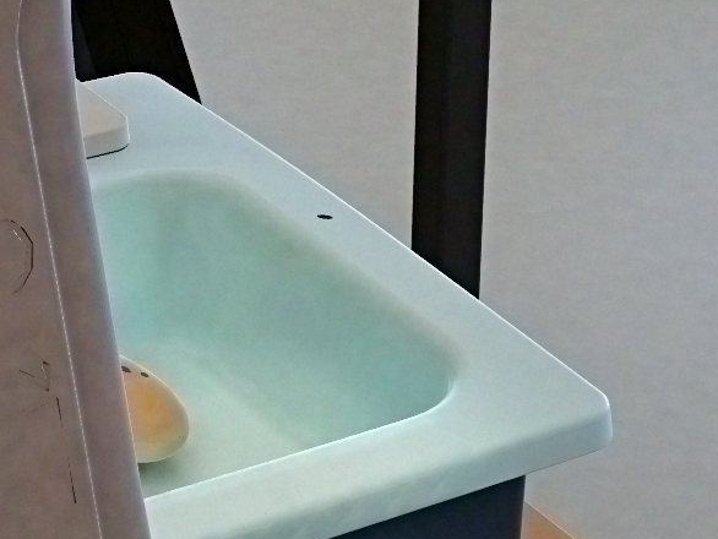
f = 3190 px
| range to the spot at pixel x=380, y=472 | 31.8 inches. |
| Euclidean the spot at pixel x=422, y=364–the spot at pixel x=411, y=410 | 0.6 inches. |
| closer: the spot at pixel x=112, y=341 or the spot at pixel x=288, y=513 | The spot at pixel x=112, y=341. |
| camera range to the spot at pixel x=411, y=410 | 34.8 inches. |
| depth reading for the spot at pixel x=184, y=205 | 38.0 inches. |
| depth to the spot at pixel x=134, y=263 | 38.1 inches. |
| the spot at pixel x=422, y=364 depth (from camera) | 34.5 inches. |
